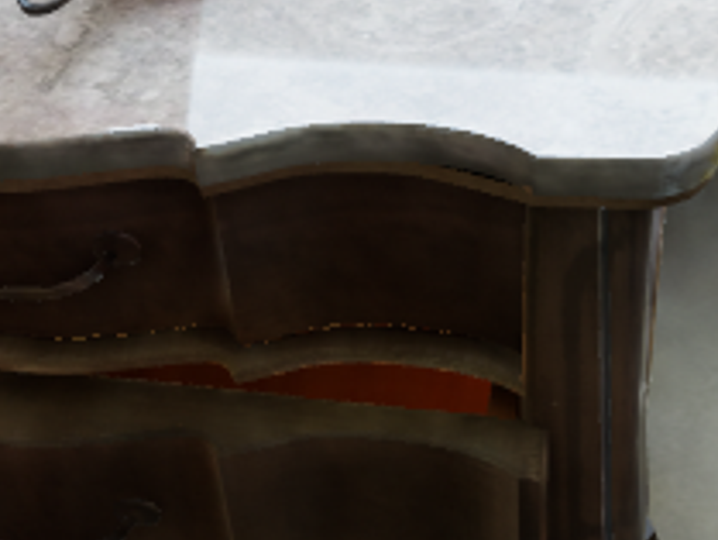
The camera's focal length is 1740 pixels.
hey which is further back, the point at (699, 345) or the point at (214, 101)
Answer: the point at (699, 345)
Distance from the point at (273, 149) to the point at (66, 527)?
Answer: 21.8 centimetres
Check the photo: how much farther is the point at (66, 527) than the point at (5, 101)?
Answer: 10.6 centimetres
